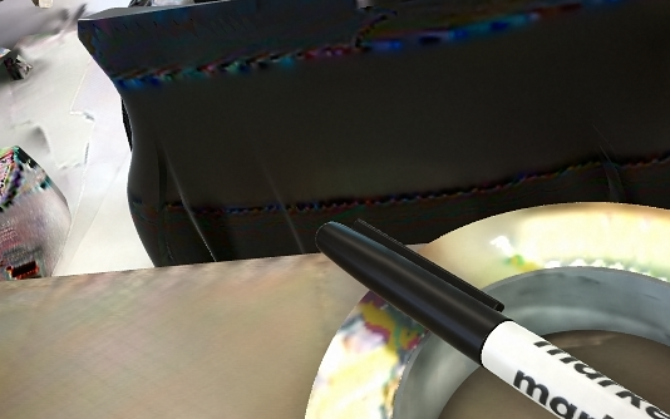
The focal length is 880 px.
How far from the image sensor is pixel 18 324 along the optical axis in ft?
0.920

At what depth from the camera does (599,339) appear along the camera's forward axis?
21.3 centimetres

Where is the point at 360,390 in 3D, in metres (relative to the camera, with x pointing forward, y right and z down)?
(0.193, 0.006, 0.040)

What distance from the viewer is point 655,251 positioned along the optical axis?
0.198 m

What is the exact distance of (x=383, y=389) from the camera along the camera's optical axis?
192 millimetres

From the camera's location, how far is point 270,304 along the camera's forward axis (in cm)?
25.4

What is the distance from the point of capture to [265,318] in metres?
0.250

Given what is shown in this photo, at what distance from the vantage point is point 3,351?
0.273 meters

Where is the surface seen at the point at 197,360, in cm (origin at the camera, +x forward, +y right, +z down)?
(24.6, -3.8, 4.2)

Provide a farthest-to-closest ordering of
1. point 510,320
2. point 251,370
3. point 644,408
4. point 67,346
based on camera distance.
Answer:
point 67,346 > point 251,370 > point 510,320 > point 644,408

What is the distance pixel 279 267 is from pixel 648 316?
4.22 inches

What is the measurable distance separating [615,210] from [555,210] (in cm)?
1.4

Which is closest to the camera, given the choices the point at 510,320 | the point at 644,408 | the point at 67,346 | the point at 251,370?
the point at 644,408

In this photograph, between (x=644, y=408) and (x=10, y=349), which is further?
(x=10, y=349)

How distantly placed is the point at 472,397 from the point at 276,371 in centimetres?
5.3

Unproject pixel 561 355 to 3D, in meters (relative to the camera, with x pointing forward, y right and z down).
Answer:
(0.172, 0.044, 0.028)

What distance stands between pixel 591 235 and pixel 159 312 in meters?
0.129

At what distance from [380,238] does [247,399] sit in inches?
2.28

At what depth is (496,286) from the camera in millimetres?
204

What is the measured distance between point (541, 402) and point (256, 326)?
0.099 meters

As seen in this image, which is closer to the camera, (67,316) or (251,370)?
(251,370)

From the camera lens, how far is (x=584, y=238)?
0.677ft
